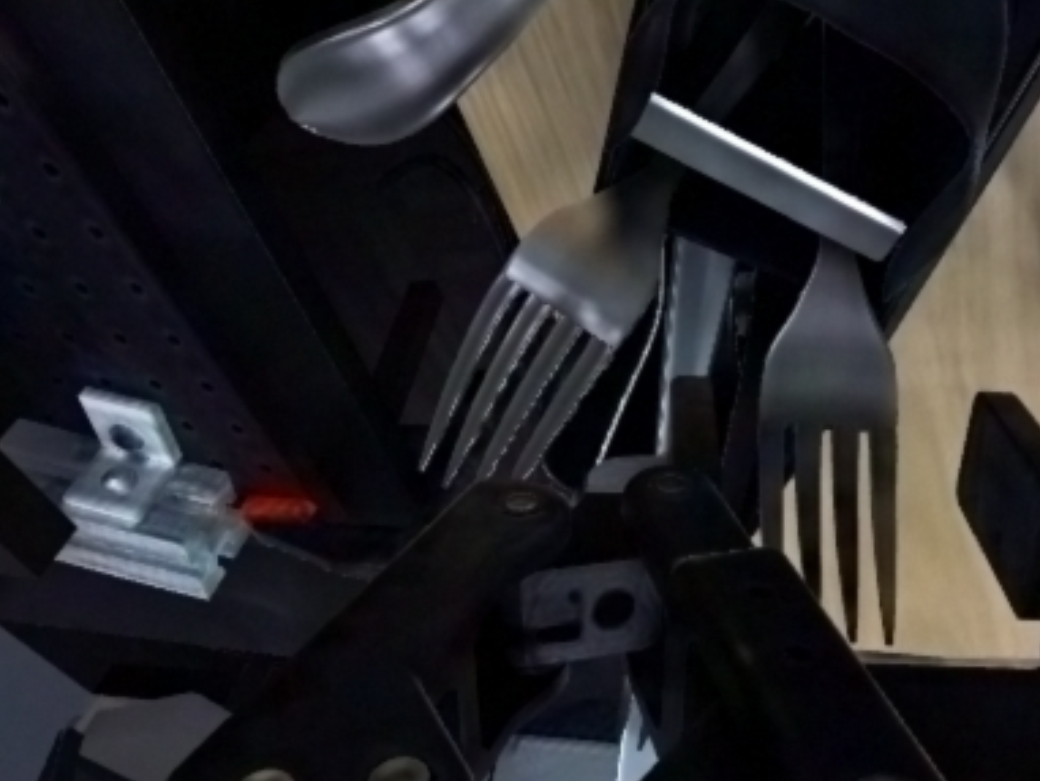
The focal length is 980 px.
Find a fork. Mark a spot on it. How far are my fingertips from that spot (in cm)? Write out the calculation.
Where the fingertips would meet: at (835, 427), depth: about 17.2 cm
Fork: at (818, 355), depth: about 18.1 cm
Ahead = object depth - fingertip depth = 18.1 - 17.2 = 0.9 cm
Right of the fingertips: about -0.2 cm
Down from the fingertips: about -1.3 cm
Distance = sqrt(ahead^2 + right^2 + down^2) = sqrt(0.9^2 + (-0.2)^2 + (-1.3)^2) = 1.6 cm
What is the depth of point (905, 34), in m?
0.14
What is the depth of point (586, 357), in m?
0.17
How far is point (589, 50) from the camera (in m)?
0.28
